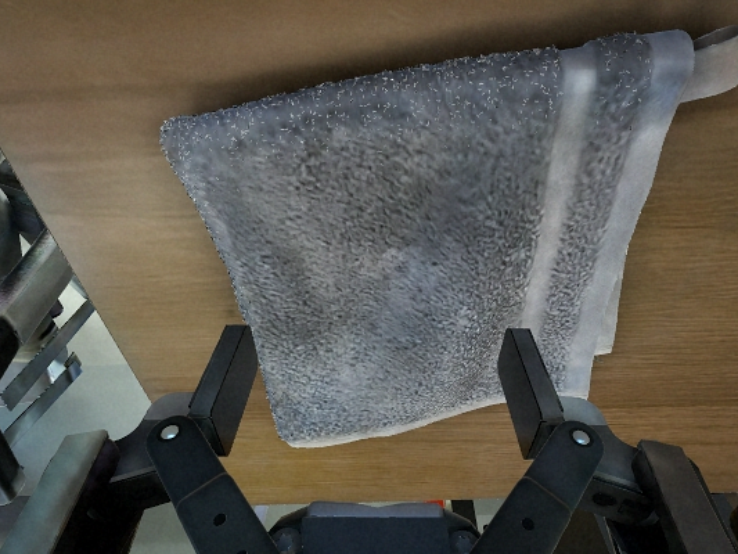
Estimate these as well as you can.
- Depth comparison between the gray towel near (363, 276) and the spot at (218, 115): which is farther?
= gray towel near (363, 276)
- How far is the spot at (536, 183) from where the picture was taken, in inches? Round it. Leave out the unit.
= 6
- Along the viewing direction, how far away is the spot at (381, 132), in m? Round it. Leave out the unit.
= 0.14
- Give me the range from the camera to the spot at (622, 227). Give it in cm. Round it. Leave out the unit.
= 16
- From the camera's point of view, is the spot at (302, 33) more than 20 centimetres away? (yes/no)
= No
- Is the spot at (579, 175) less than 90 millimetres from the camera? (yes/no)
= No
